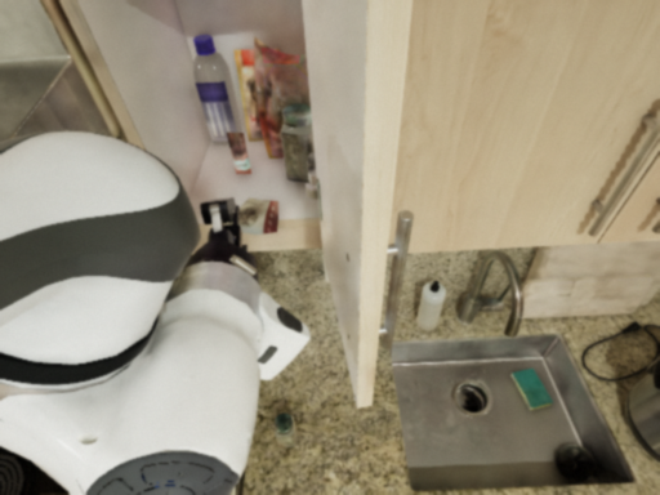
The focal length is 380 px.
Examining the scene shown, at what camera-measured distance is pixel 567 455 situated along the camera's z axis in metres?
1.028

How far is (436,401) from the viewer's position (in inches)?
45.33

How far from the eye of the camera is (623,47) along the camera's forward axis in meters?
0.381

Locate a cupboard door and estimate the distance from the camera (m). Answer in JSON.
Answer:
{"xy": [368, 61], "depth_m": 0.158}

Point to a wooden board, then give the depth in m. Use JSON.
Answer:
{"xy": [543, 298], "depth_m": 1.120}

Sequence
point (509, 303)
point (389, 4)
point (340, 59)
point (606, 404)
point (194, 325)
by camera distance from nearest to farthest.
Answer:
point (389, 4) → point (340, 59) → point (194, 325) → point (606, 404) → point (509, 303)

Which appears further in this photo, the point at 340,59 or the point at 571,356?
the point at 571,356

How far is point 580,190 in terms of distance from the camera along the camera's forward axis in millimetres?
515

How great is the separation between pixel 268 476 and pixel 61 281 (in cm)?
94.0

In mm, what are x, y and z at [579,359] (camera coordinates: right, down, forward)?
(711, 318, 1076)

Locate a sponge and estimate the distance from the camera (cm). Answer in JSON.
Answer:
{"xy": [536, 388], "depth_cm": 114.7}

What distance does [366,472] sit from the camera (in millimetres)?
908

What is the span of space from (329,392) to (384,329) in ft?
2.352

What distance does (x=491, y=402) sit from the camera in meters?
1.141

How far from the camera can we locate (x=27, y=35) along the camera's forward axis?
357mm

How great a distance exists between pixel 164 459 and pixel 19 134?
34.1cm

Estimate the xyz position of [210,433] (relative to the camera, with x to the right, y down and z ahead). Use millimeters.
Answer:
(-59, 93, 187)

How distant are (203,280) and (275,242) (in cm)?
31.2

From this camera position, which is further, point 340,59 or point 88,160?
point 340,59

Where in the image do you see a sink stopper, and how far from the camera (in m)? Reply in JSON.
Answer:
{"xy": [574, 465], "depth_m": 1.002}

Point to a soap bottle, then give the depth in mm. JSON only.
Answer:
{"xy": [433, 313], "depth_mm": 1085}

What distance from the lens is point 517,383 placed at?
3.820 feet
